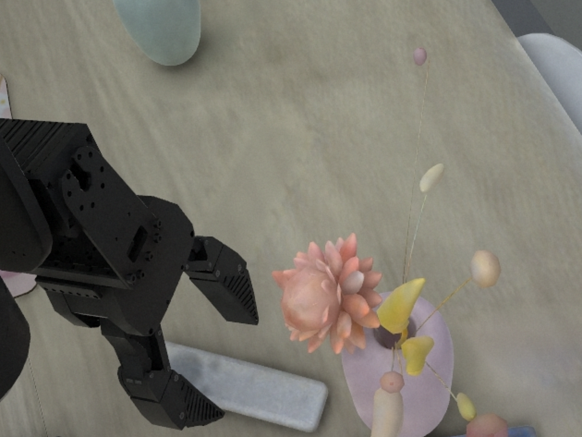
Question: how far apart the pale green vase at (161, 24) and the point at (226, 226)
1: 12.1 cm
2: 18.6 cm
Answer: 2: 18.6 cm

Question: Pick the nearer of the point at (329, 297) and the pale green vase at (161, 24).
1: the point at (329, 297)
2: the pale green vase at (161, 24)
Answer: 1: the point at (329, 297)

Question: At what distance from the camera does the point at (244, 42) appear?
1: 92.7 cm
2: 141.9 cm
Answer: 1: 92.7 cm

